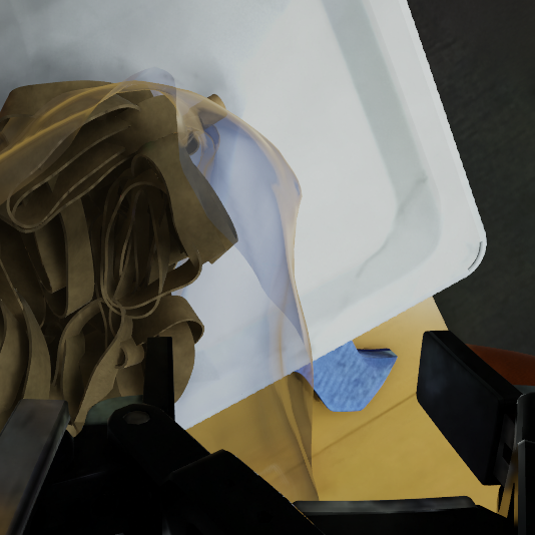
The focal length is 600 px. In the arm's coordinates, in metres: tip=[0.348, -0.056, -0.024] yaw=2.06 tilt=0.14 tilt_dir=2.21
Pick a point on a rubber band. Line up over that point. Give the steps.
Rubber band: pixel (79, 260)
Going straight down, the gripper lands at: (279, 337)
Gap right in the picture ≈ -0.060 m
Gap up in the picture ≈ 0.019 m
Picture right, in the arm's axes = (cos(yaw), sin(yaw)) = (cos(2.06), sin(2.06)) = (-0.470, 0.883)
Picture up, in the arm's axes = (-sin(yaw), cos(yaw)) = (-0.883, -0.470)
Move = gap right × picture right + gap up × picture up = -0.060 × (-0.470, 0.883) + 0.019 × (-0.883, -0.470) = (0.011, -0.062) m
Target = tip + move = (0.348, -0.056) + (0.011, -0.062) = (0.359, -0.118) m
Length of the move = √(0.011² + (-0.062)²) = 0.063 m
Already lined up (within 0.02 m)? 0.063 ≥ 0.02, so no
